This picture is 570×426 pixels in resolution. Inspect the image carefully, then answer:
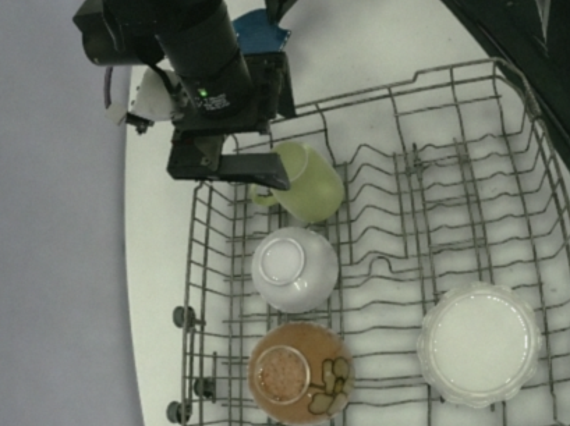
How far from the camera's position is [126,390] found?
1.765ft

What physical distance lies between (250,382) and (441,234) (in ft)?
0.95

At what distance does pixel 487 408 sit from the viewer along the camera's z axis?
35.2 cm

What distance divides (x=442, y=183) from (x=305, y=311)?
0.24 m

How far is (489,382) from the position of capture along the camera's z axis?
31.8 cm

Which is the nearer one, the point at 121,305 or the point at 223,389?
the point at 223,389

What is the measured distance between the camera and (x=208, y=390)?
0.46m

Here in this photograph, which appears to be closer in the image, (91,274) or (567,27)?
(567,27)

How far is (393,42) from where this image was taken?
59.5 cm

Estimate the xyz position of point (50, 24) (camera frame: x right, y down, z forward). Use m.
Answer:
(-0.506, -0.395, 0.653)

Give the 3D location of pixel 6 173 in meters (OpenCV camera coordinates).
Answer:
(-0.417, -0.056, 0.473)

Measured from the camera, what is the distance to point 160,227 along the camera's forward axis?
649 mm

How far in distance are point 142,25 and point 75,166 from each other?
20.16 inches

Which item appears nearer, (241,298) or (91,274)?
(241,298)

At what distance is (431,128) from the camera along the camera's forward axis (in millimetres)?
509

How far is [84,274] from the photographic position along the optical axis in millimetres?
564

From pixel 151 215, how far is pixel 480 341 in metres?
0.56

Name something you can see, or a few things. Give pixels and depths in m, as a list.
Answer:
- brown bowl (296, 354): 0.392 m
- grey wire dish rack (174, 415): 0.400 m
- green mug (312, 188): 0.445 m
- white scalloped bowl (468, 334): 0.347 m
- plain white round bowl (291, 276): 0.445 m
